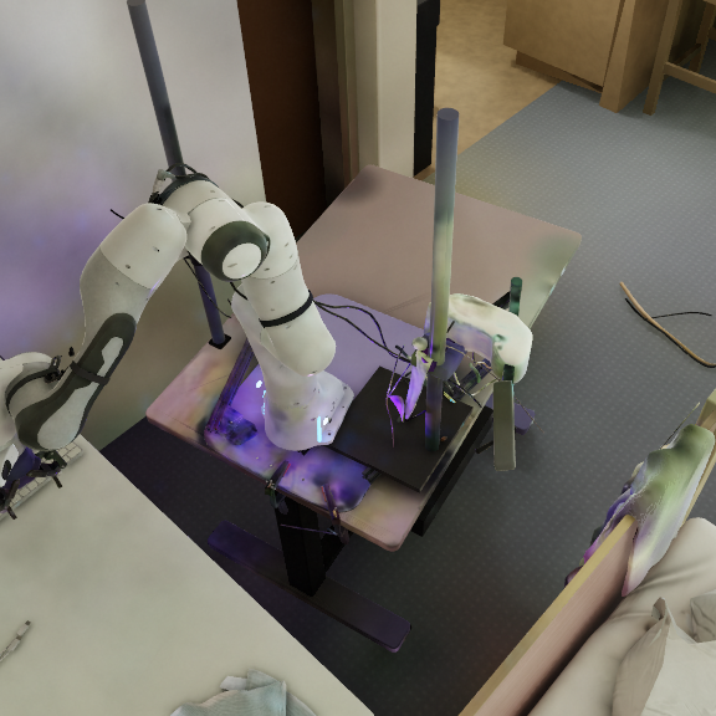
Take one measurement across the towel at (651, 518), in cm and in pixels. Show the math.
Real size: about 13.9 cm
Endpoints: (619, 497), (675, 534)
Size in the image = sqrt((675 - 619)^2 + (534 - 497)^2) = 67 px
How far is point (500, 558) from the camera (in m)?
2.569
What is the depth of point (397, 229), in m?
2.424
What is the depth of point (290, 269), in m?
1.516
